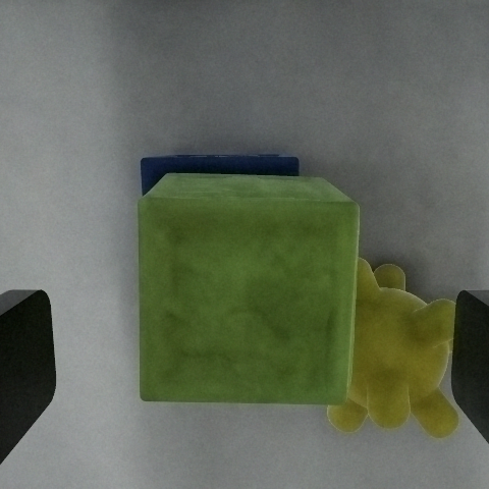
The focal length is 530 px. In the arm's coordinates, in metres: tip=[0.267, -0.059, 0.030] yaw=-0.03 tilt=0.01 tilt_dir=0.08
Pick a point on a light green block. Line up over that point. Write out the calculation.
Light green block: pixel (206, 321)
Going straight down, the gripper lands at: (252, 294)
Gap right in the picture ≈ -0.012 m
Gap up in the picture ≈ -0.007 m
Picture right, in the arm's axes = (cos(yaw), sin(yaw)) = (cos(-0.03), sin(-0.03)) = (1.000, -0.030)
Picture up, in the arm's axes = (-sin(yaw), cos(yaw)) = (0.030, 1.000)
Move = gap right · picture right + gap up · picture up = -0.012 · (1.000, -0.030) + (-0.007) · (0.030, 1.000) = (-0.012, -0.007) m
New position = tip + move = (0.267, -0.059) + (-0.012, -0.007) = (0.255, -0.066) m
Length of the move = √((-0.012)² + (-0.007)²) = 0.014 m
Already lined up (within 0.02 m)? 0.014 < 0.02, so yes
